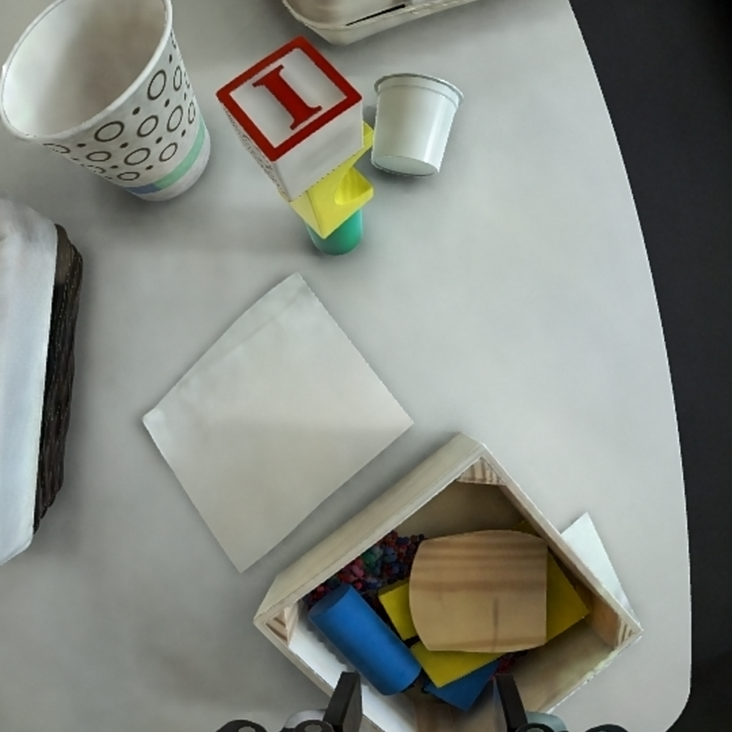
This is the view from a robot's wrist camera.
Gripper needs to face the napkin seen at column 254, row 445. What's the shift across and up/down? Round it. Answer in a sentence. For the TCP to aim directly at the napkin seen at column 254, row 445, the required in-plane correction is 9 cm to the left and 9 cm up.
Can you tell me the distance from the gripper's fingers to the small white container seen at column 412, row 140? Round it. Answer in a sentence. The small white container seen at column 412, row 140 sits 25 cm from the gripper's fingertips.
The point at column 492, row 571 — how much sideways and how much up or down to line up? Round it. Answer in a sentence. The lateral and vertical move bringing the gripper in line with the point at column 492, row 571 is 3 cm to the right and 3 cm up.
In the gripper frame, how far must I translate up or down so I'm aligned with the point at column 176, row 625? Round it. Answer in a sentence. In the gripper frame, the vertical correction needed to align with the point at column 176, row 625 is 3 cm down.
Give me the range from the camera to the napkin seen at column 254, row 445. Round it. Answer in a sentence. In this image, the depth of the napkin seen at column 254, row 445 is roughly 25 cm.
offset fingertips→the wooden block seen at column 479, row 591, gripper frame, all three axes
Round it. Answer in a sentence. Your fingertips get to the wooden block seen at column 479, row 591 if you move the hand 2 cm to the right, 2 cm up and 7 cm forward.
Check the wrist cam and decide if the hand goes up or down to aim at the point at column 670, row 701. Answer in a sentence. In the camera picture, the vertical way to aim at the point at column 670, row 701 is down.
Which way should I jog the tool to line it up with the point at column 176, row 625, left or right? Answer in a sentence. For alignment with the point at column 176, row 625, the direction of travel is left.
